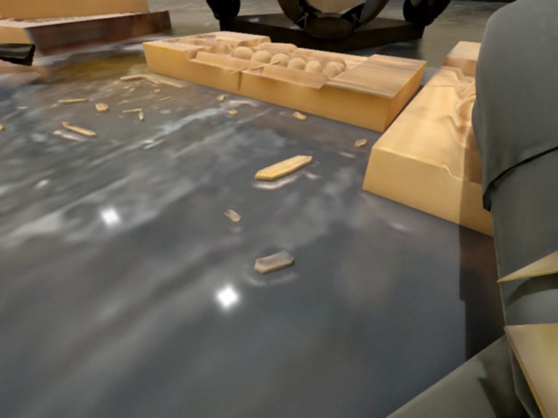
the light wooden carved board @ 282,68 distance from lens:
245 millimetres
nearest to cam (the wood chip @ 288,164|pixel 435,173):
pixel 435,173
pixel 486,125 depth from viewpoint:
77 millimetres
depth order pixel 381,120 vs pixel 376,3 - farther:
pixel 376,3
pixel 479,109 depth value:
91 millimetres
sensor-to-pixel 387,141 distance:
141 millimetres
pixel 151,14 range from camera:
551 millimetres
